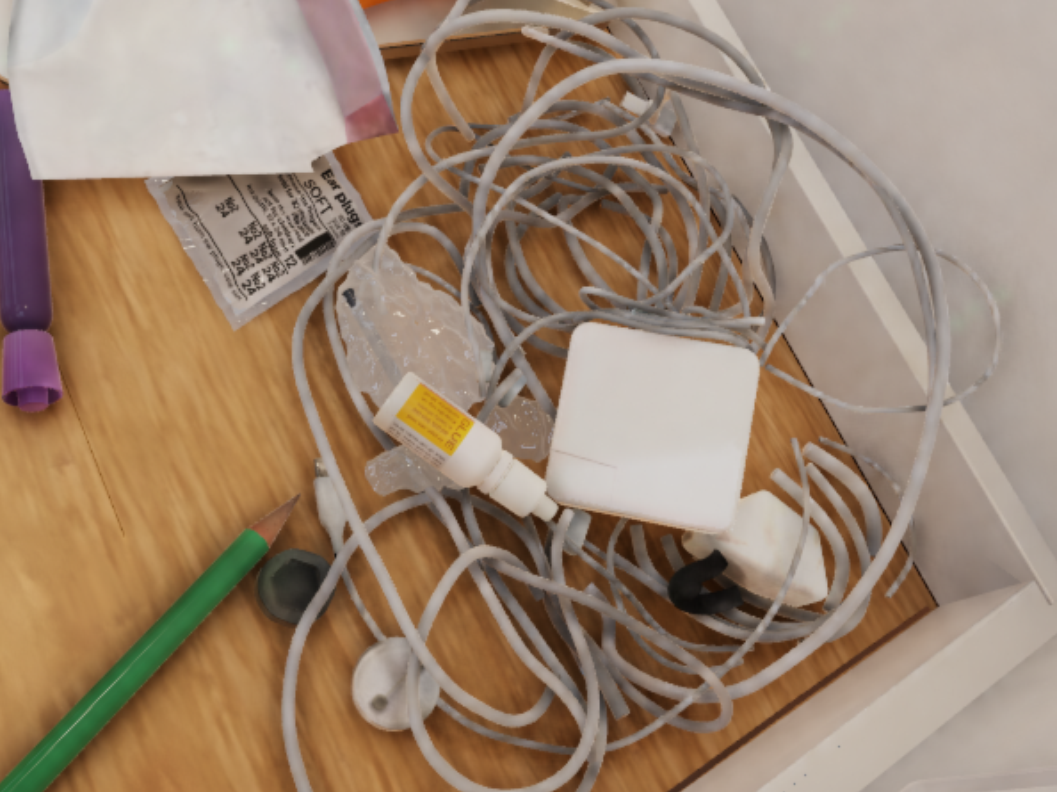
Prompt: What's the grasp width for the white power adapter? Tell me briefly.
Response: Probably around 7.3 centimeters.

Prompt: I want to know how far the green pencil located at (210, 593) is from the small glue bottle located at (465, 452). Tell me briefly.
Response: Around 9.8 centimeters, point to point.

